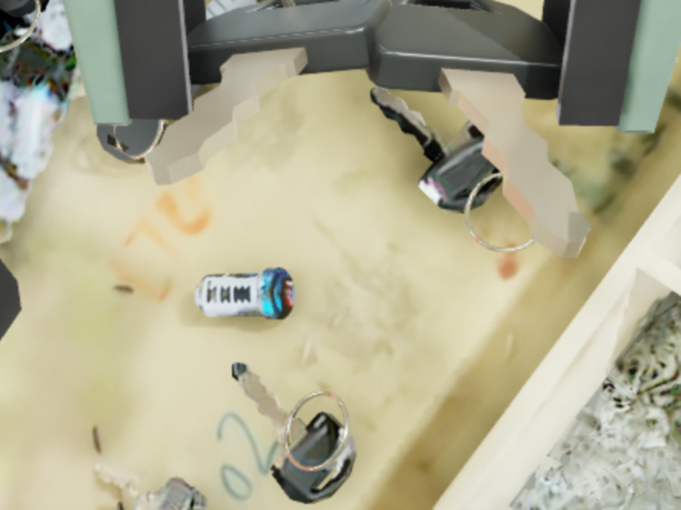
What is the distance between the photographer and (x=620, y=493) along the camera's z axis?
266mm

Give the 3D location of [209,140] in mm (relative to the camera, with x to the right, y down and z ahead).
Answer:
(-13, -12, 108)

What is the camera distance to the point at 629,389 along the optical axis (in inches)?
10.90

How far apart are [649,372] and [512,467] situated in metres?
0.044

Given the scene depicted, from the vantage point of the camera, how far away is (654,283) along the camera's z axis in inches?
10.44

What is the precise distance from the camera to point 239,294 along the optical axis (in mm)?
327

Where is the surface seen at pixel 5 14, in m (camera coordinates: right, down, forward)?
(-0.120, -0.086, 0.382)

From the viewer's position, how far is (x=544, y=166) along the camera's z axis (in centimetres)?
11.6

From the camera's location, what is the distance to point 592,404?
0.921 ft

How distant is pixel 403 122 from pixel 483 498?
0.396 feet

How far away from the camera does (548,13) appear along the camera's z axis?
0.469 ft

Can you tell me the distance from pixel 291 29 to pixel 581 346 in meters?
0.147

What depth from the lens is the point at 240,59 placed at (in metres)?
0.132

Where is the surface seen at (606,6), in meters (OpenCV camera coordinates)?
(0.031, -0.029, 0.124)

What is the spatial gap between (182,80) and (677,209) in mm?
156

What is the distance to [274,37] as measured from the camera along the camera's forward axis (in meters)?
0.132

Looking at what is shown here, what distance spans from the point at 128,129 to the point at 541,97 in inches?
10.16
